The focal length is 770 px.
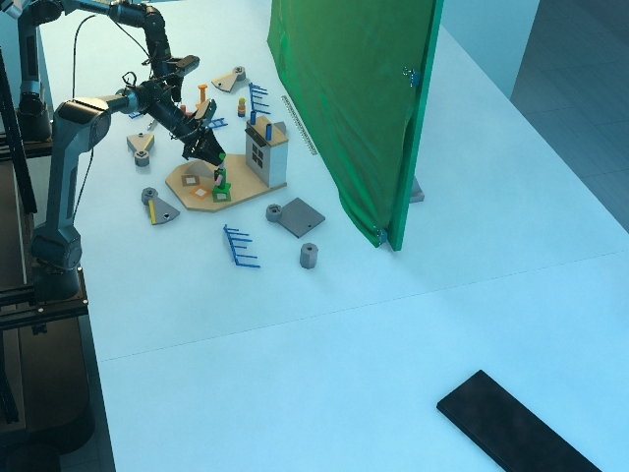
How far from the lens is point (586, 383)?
5.396 feet

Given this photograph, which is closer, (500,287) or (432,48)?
(432,48)

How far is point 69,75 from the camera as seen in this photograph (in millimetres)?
2343

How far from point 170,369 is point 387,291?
0.534 m

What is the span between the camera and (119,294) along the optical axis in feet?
5.652

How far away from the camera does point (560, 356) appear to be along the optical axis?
1694mm

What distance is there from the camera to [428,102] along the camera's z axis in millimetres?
2392

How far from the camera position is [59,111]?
155.7 cm

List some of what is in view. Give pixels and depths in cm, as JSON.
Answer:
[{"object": "landing", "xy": [291, 217], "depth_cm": 193.3}, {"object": "step", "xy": [137, 145], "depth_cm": 207.4}, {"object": "black rectangular slab", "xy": [504, 427], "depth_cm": 152.5}, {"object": "stair tread", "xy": [223, 84], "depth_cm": 235.0}, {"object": "green screen board", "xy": [354, 111], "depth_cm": 194.1}]

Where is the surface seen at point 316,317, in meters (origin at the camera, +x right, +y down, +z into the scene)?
(0.006, 0.182, 1.721)

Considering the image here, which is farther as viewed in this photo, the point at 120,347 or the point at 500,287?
the point at 500,287

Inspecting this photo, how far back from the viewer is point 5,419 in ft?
6.671

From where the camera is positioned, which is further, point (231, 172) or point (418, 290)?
point (231, 172)

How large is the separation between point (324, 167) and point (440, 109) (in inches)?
19.15

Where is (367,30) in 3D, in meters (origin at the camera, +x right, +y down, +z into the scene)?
(0.122, -0.477, 1.783)

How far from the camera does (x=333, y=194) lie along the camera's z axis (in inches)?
80.11

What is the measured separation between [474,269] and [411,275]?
161mm

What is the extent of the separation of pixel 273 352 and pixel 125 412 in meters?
0.329
